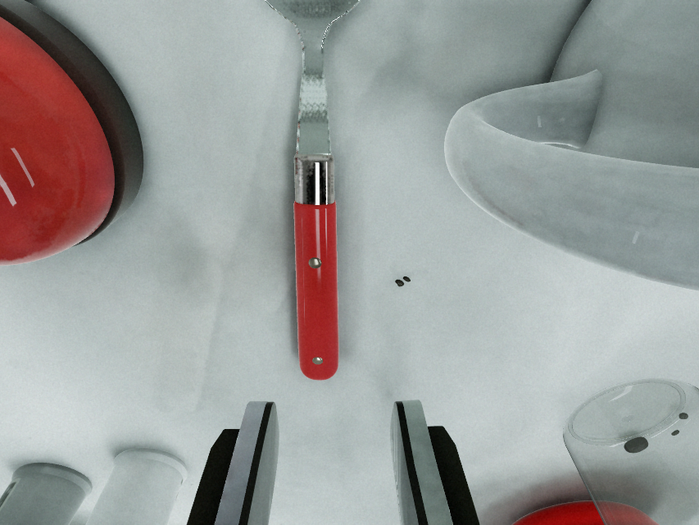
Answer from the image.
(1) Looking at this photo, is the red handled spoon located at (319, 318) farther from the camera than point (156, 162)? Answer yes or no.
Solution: yes
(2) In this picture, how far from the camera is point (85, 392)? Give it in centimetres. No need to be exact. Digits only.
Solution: 17
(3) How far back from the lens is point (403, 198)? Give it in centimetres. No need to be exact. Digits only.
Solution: 12
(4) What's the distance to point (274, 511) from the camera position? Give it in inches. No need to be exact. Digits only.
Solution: 10
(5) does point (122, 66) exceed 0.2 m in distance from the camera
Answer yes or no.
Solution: no
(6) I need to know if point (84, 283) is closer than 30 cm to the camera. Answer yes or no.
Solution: yes
